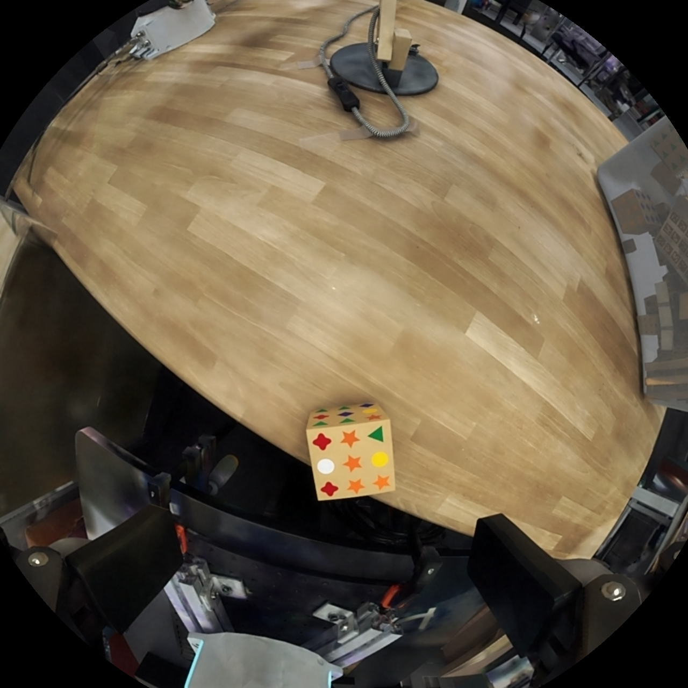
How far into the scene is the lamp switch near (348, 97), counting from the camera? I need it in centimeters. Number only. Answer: 21.3
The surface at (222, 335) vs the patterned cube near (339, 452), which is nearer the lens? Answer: patterned cube near (339, 452)
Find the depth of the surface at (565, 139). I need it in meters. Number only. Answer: 0.243
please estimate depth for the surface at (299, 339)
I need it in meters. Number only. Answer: 0.228
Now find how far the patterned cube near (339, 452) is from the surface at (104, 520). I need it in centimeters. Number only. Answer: 36.6
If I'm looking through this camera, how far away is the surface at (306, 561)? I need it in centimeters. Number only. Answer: 22.1
